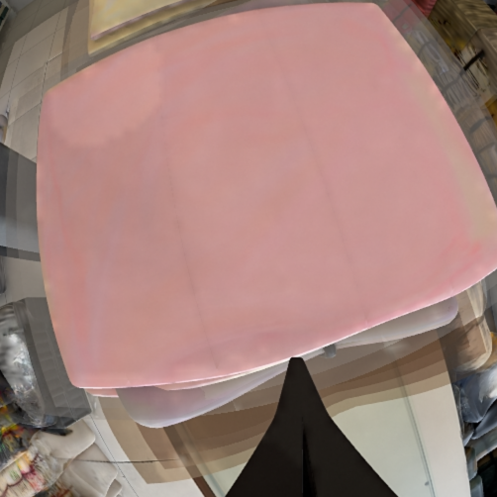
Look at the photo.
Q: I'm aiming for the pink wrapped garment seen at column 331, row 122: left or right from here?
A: Right
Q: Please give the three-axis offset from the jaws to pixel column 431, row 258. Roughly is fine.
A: 8 centimeters to the right / 1 centimeter up / 5 centimeters forward
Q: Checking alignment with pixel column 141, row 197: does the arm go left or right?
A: Left
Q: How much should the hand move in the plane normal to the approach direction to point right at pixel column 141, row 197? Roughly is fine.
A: 8 centimeters to the left and 4 centimeters up
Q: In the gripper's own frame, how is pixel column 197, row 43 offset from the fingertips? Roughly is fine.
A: 7 centimeters to the left, 13 centimeters up and 14 centimeters forward
